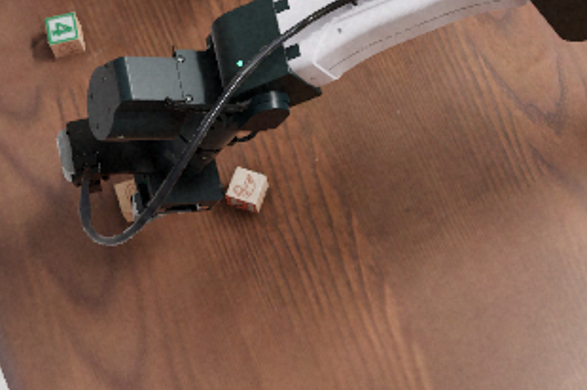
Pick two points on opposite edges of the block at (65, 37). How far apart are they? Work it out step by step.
Physical size ~ 3.9 cm
Edge pixels: (60, 15), (69, 54)
Size in pixels = sqrt((69 - 60)**2 + (54 - 15)**2) = 40 px
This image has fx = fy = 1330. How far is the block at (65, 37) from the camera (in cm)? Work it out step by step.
Distance from the camera = focal length * physical size / size in pixels = 1330 * 3.9 / 40 = 129.7 cm
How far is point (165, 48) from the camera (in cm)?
130.3
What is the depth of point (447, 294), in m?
1.219
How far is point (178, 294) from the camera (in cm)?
122.5
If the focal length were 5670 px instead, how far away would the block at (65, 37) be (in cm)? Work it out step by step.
Distance from the camera = focal length * physical size / size in pixels = 5670 * 3.9 / 40 = 552.8 cm
